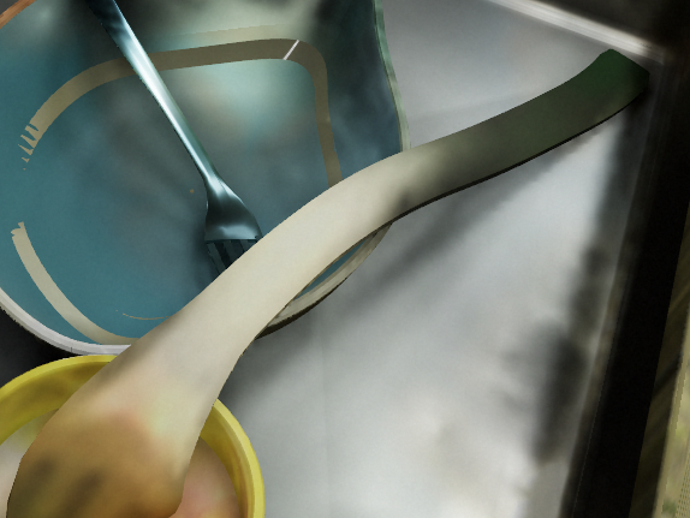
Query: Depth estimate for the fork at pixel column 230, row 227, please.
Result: Roughly 0.437 m.
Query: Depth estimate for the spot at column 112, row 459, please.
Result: Roughly 0.307 m.
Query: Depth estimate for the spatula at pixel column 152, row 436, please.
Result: Roughly 0.309 m.
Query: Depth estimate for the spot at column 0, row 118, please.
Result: Roughly 0.431 m.
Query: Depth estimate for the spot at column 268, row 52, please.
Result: Roughly 0.502 m.
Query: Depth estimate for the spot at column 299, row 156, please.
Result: Roughly 0.481 m.
